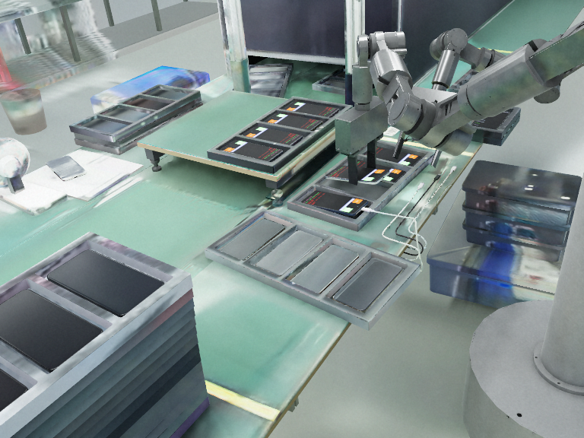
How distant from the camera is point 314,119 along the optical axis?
160.3cm

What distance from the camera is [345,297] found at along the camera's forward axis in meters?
1.091

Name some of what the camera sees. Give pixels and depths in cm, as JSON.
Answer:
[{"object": "green raised platform", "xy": [182, 131], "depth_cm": 163.3}, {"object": "gray tray", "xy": [287, 287], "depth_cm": 112.4}]

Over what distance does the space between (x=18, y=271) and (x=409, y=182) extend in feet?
3.194

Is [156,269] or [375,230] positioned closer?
[156,269]

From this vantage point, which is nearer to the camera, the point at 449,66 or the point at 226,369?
the point at 226,369

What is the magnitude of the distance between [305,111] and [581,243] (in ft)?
2.709

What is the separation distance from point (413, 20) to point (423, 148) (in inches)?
22.78

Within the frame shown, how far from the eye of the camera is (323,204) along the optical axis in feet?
4.527

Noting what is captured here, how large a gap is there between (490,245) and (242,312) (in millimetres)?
1279

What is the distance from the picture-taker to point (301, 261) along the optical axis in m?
1.188

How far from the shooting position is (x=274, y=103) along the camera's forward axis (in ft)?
5.811

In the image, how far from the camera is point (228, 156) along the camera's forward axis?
142.2 centimetres

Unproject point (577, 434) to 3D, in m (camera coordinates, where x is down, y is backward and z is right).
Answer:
(0.488, -1.270, 0.647)

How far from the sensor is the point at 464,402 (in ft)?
5.105

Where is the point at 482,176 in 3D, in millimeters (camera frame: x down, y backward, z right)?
(-147, -1918, 652)

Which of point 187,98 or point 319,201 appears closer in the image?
point 319,201

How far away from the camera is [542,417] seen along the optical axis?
131.4cm
